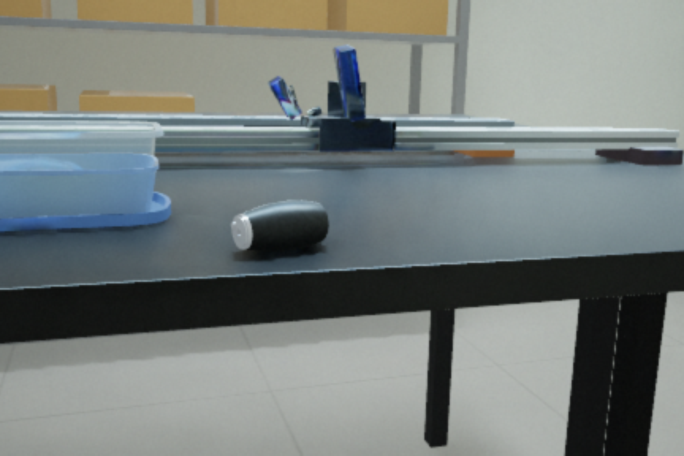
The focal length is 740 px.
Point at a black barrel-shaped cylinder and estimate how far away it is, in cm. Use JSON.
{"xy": [301, 224], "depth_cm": 38.7}
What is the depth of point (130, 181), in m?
0.440
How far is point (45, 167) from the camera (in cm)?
49.2
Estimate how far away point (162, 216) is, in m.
0.453
